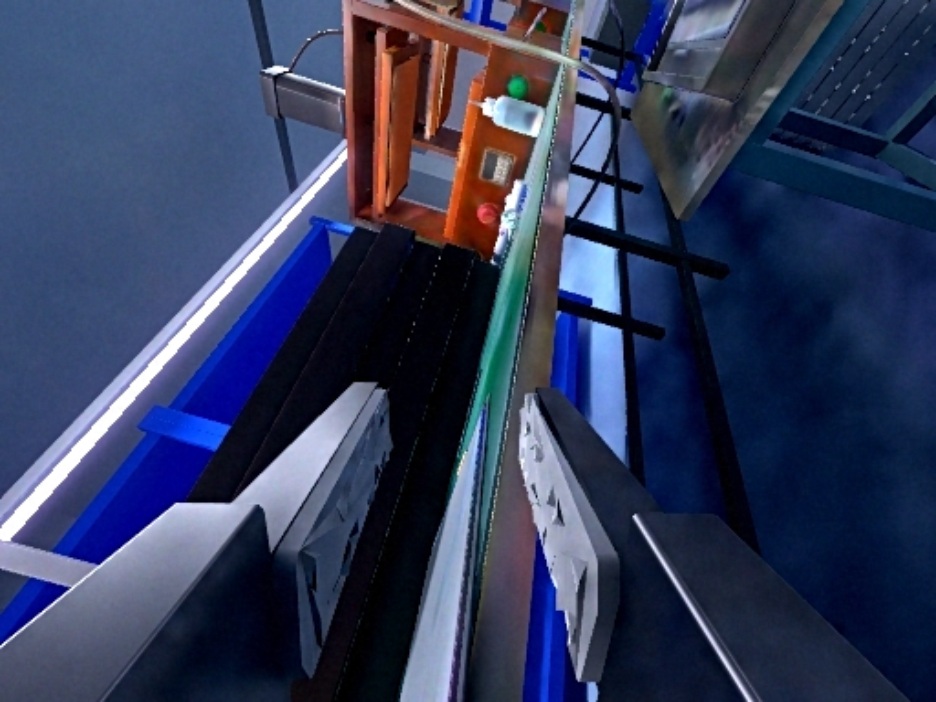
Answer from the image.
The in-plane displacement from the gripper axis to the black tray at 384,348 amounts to 8.4 centimetres left and 7.3 centimetres down.
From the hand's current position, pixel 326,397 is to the left.
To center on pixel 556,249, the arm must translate right.
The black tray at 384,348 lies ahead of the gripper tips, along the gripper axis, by 31.8 centimetres.
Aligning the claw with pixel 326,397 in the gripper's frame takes 12.5 centimetres left and 10.2 centimetres down.
